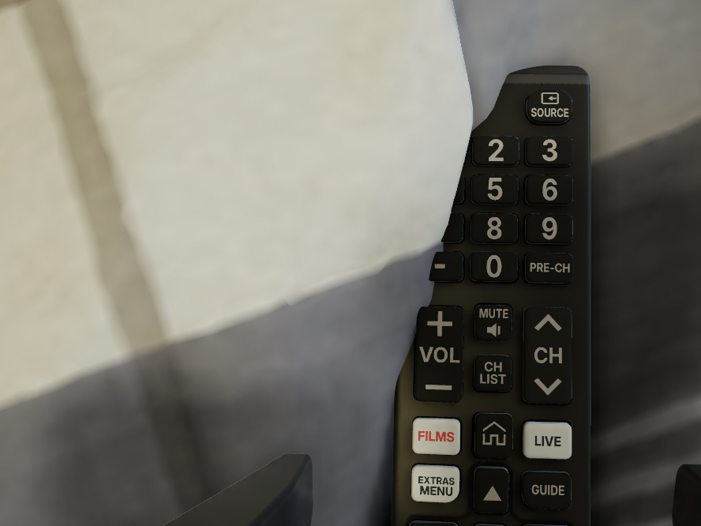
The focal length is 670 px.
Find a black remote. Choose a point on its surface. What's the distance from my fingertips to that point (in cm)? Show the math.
Where the fingertips would meet: pixel (491, 491), depth: about 10.5 cm
Black remote: pixel (480, 462), depth: about 14.4 cm
Ahead = object depth - fingertip depth = 14.4 - 10.5 = 3.9 cm
Right of the fingertips: about 0.3 cm
Down from the fingertips: about 0.6 cm
Straight-line distance = sqrt(ahead^2 + right^2 + down^2) = sqrt(3.9^2 + 0.3^2 + 0.6^2) = 4.0 cm
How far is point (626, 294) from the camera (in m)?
0.156
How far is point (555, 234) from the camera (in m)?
0.146
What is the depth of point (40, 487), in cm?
13.1
